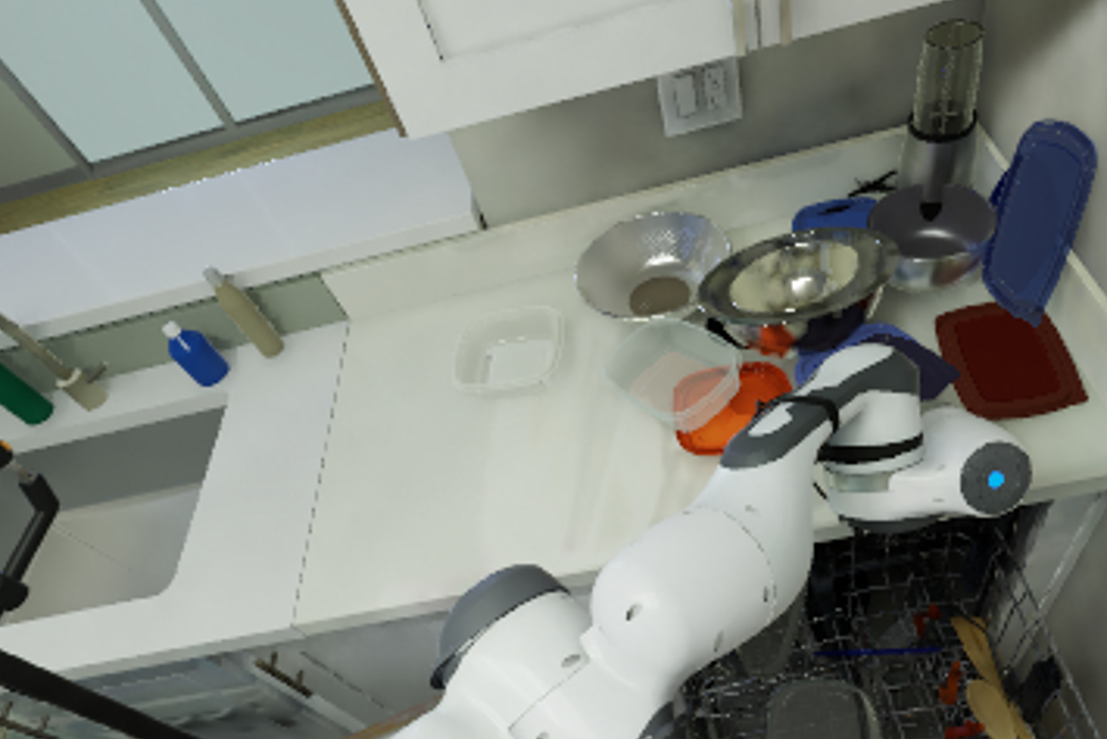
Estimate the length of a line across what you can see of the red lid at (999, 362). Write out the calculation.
Real span: about 15.3 cm
Opposite edges: (960, 376), (1062, 342)
Span in pixels = sqrt((1062 - 960)^2 + (376 - 342)^2) = 108 px
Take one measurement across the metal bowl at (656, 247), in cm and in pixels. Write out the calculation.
Real span: about 21.7 cm
Opposite edges: (615, 317), (683, 212)
Span in pixels = sqrt((683 - 615)^2 + (317 - 212)^2) = 125 px
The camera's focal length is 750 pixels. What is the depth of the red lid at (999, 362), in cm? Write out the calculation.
Depth = focal length * real span / span in pixels = 750 * 15.3 / 108 = 106.2 cm
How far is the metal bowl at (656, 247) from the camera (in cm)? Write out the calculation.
Depth = focal length * real span / span in pixels = 750 * 21.7 / 125 = 130.2 cm
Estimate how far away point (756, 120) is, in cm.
121.3
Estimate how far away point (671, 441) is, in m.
1.100
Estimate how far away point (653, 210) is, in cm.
130.5
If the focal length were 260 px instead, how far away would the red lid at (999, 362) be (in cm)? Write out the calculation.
Depth = focal length * real span / span in pixels = 260 * 15.3 / 108 = 36.8 cm
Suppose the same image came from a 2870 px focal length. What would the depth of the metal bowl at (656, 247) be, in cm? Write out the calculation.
Depth = focal length * real span / span in pixels = 2870 * 21.7 / 125 = 498.2 cm
